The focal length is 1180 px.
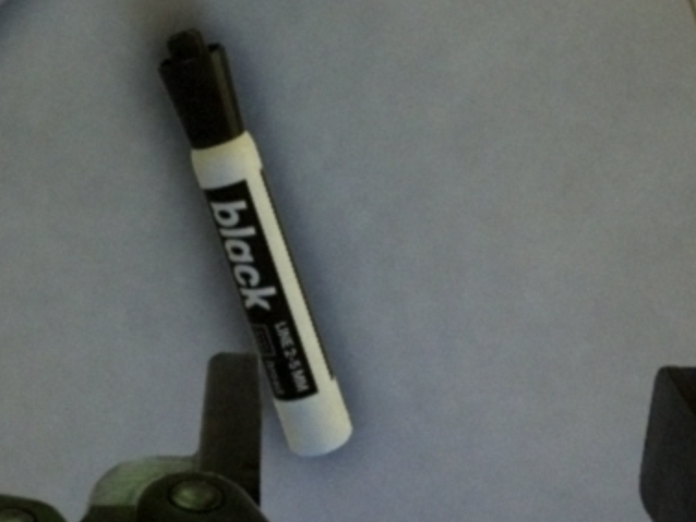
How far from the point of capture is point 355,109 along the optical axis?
0.321 m

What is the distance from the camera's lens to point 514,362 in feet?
1.145

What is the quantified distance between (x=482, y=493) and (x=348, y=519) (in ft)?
0.136

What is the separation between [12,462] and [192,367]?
0.198 feet

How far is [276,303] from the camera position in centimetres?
31.6

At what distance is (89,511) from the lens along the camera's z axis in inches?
4.90

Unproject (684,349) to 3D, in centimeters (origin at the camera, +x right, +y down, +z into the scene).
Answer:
(9.8, 2.6, 35.3)

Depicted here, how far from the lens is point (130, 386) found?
13.33 inches

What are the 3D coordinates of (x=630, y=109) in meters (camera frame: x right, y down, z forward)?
(0.077, -0.042, 0.330)

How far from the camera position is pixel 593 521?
368 millimetres

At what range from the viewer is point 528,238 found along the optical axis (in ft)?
1.108

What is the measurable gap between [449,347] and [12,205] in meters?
0.130

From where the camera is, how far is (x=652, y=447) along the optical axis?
0.168 m

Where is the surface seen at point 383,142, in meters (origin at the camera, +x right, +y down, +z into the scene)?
(0.010, -0.032, 0.325)

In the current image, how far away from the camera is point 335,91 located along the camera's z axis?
12.56 inches
